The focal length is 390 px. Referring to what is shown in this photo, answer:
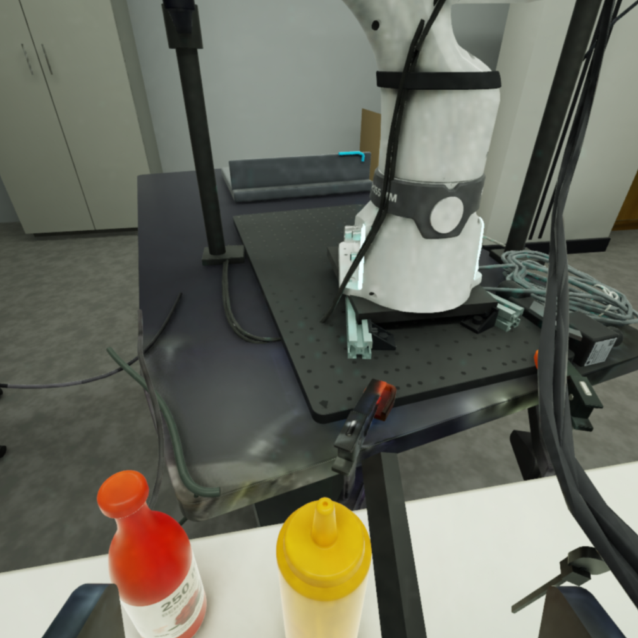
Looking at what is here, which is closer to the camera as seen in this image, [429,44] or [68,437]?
[429,44]

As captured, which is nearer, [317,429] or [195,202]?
[317,429]

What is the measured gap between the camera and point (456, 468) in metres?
1.159

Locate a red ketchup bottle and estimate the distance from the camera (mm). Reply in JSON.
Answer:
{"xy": [169, 581], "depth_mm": 152}

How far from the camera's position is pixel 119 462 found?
1.173m

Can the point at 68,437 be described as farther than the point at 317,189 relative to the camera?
Yes

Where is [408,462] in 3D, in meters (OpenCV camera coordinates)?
(0.276, 0.442, 1.178)

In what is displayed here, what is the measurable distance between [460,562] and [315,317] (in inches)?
12.71

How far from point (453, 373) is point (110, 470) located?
1143 mm

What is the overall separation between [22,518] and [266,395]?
1079mm

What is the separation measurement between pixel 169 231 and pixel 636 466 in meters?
0.797

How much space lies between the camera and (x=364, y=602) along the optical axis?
0.199 m

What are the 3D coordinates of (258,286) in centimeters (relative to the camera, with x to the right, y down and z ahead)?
(-9.1, -4.9, 59.2)

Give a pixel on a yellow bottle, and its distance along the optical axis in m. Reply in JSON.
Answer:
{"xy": [334, 567], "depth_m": 0.128}

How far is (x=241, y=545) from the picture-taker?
223mm

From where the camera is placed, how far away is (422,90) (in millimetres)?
345

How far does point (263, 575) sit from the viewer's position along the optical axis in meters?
0.210

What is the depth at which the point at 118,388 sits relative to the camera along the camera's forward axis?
1.453 meters

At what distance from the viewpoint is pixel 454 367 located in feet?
1.345
